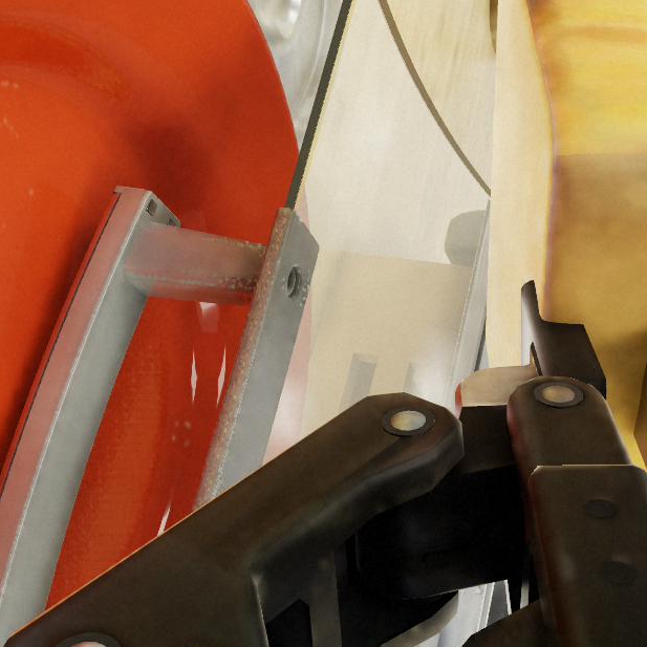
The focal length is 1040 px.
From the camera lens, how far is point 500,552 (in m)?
0.123

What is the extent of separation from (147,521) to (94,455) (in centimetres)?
3.9

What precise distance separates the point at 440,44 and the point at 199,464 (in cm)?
27.9

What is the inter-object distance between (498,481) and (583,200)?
0.039 m

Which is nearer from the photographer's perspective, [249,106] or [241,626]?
[241,626]

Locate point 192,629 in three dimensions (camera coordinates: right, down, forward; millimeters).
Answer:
(-11, 26, 89)

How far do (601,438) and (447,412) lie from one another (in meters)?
0.018

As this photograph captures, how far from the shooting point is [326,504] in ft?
0.346

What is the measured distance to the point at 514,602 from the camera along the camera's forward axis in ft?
0.407

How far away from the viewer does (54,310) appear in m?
0.255

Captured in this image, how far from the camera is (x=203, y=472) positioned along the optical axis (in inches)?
8.73

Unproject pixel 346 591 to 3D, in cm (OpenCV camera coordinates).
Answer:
(0.3, 3.2, 12.6)

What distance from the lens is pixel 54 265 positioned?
0.252 meters

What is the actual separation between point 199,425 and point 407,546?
20.6 cm

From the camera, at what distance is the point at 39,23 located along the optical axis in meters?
0.218

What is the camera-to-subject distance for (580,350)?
0.457 feet

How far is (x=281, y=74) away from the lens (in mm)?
341

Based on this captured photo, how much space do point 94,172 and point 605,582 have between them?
0.670 feet

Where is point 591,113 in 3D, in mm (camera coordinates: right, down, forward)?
(35, -27, 134)
